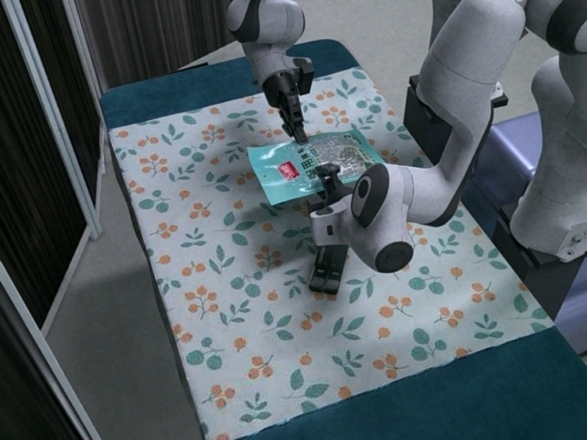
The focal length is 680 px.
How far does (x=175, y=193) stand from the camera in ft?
5.199

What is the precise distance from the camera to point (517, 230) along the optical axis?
4.741 feet

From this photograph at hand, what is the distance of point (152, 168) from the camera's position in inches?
64.61

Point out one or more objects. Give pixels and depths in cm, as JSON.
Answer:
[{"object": "black folded stand", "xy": [333, 256], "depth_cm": 143.2}]

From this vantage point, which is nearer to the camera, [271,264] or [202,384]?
[202,384]

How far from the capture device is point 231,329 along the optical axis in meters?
1.336

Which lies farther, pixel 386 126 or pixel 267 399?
pixel 386 126

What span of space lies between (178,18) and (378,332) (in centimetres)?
179.9

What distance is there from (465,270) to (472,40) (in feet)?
1.998

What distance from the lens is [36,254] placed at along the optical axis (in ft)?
6.741

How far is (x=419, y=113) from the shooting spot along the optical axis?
1.799 metres

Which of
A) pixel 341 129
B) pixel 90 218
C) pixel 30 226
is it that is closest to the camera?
pixel 341 129

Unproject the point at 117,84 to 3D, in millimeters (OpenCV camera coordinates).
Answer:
(-691, -533, 2673)

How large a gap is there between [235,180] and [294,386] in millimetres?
554

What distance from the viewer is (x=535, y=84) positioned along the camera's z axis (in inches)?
49.73

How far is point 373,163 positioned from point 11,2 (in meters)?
1.048

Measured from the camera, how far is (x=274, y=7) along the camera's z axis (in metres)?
1.458

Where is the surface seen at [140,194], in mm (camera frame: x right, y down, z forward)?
(-357, -59, 1585)
